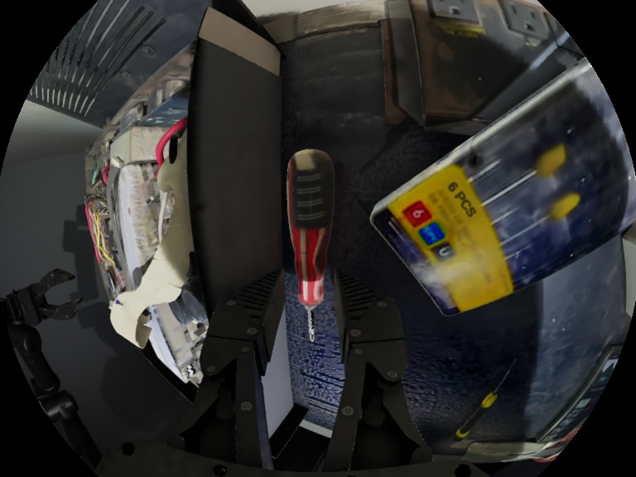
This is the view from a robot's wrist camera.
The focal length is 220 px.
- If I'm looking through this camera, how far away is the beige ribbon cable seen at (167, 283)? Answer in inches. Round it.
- 5 in.
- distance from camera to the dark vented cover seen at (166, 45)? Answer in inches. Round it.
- 5 in.
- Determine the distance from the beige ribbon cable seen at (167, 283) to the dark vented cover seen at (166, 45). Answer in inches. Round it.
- 8 in.
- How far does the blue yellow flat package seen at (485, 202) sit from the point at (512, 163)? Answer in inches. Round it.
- 1 in.
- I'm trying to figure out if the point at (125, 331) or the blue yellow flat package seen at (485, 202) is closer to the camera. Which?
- The blue yellow flat package seen at (485, 202).
